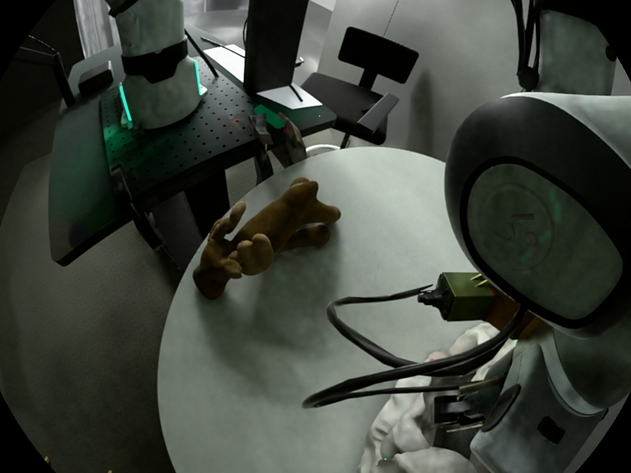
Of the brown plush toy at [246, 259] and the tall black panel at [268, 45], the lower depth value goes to the brown plush toy.
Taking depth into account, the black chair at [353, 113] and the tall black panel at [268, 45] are 63.6 cm apart.
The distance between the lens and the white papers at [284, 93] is 47.9 cm.
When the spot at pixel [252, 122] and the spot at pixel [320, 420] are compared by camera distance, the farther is the spot at pixel [252, 122].
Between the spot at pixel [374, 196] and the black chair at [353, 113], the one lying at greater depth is the black chair at [353, 113].
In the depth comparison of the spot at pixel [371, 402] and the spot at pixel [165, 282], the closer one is the spot at pixel [371, 402].
